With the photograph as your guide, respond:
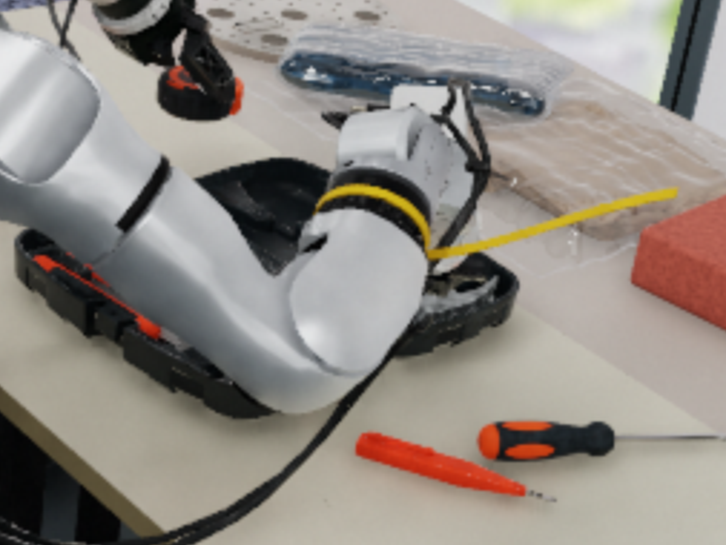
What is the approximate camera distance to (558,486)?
1339 millimetres

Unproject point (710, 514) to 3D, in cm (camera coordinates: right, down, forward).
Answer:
(21.1, 14.8, 133.6)

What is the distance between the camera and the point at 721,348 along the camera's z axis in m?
1.53

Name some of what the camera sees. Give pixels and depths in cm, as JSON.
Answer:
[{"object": "black tool case", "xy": [193, 374], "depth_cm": 133.8}, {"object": "bagged blue-grey cloth", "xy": [495, 84], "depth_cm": 177.3}, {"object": "orange voltage tester screwdriver", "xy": [394, 454], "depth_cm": 132.3}]

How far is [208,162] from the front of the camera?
5.524 feet

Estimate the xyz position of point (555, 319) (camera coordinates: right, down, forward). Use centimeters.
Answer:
(13.4, 3.3, 153.3)

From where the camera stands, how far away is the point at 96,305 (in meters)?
1.40

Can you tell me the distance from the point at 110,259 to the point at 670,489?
46.1cm

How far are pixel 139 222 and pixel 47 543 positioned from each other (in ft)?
0.64

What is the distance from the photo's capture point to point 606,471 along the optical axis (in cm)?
136.3

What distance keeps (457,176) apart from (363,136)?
67 mm

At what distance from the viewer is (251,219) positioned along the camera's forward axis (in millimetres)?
1563

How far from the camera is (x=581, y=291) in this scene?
5.179 ft

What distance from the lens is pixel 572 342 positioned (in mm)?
1507
